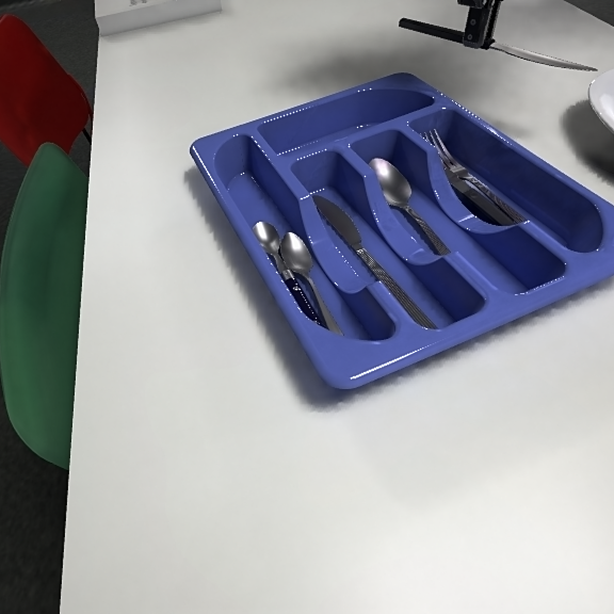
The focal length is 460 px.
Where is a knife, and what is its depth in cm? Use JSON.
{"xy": [515, 50], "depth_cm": 46.7}
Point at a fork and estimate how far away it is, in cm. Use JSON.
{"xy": [495, 210], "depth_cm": 42.5}
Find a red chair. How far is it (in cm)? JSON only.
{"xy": [15, 97], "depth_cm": 92.2}
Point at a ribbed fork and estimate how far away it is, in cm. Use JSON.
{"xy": [516, 219], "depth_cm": 42.4}
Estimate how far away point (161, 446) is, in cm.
34.0
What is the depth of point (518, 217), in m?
0.425
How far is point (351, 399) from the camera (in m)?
0.343
